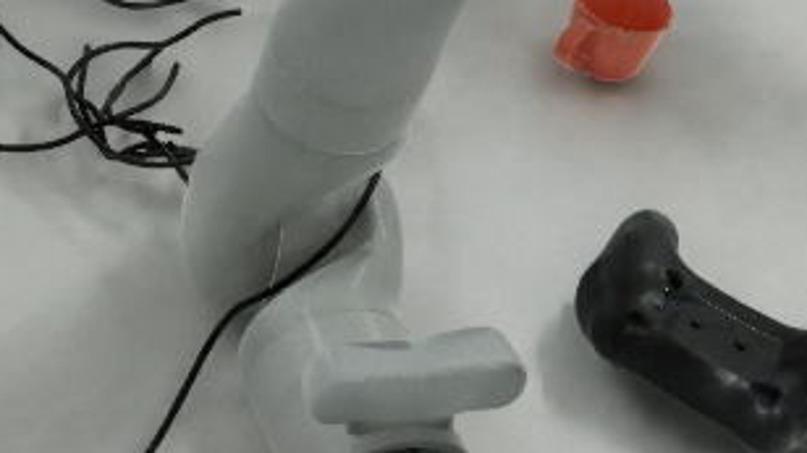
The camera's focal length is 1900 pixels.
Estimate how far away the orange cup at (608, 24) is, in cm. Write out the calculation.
Real size ~ 5.3 cm
Edges: (568, 11), (657, 40)
Apparent size = sqrt((657 - 568)**2 + (40 - 11)**2) = 94 px
Depth = focal length * real size / apparent size = 1900 * 5.3 / 94 = 107.1 cm
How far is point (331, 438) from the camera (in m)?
0.77
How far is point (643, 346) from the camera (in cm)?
88.7
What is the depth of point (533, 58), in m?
1.09
